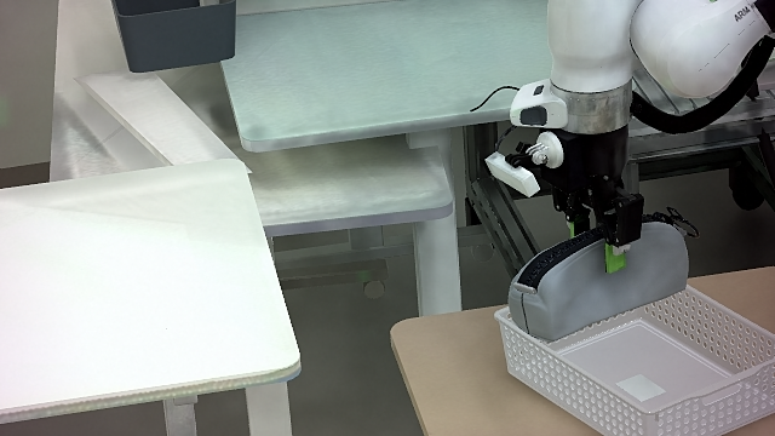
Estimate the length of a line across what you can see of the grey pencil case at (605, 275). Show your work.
Physical span ≈ 10.1 cm
Edges: (588, 231), (620, 313)
Span in the image = √((620 - 588)² + (313 - 231)²) = 88 px
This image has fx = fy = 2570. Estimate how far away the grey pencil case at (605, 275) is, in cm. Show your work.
Distance = focal length × physical span / span in the image = 2570 × 10.1 / 88 = 295.0 cm
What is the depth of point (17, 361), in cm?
302.8
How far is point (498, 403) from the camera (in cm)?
287.5
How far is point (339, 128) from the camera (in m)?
3.804
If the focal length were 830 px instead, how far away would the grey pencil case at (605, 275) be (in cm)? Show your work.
Distance = focal length × physical span / span in the image = 830 × 10.1 / 88 = 95.3 cm
